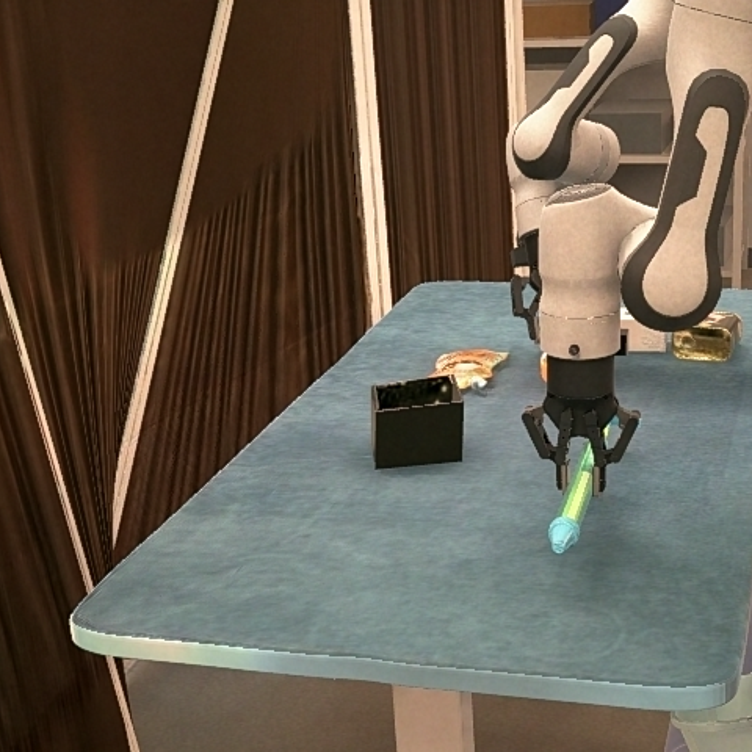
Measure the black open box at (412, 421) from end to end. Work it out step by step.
Real span ≈ 11.9 cm
Opposite edges: (371, 426), (463, 417)
Span in the image = √((463 - 371)² + (426 - 417)²) = 92 px
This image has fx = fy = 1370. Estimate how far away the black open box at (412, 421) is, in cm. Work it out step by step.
Distance = focal length × real span / span in the image = 1370 × 11.9 / 92 = 177.2 cm
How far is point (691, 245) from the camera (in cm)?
134.2
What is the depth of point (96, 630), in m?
1.407
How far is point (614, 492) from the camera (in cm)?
167.1
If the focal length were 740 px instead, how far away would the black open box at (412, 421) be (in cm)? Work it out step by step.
Distance = focal length × real span / span in the image = 740 × 11.9 / 92 = 95.7 cm
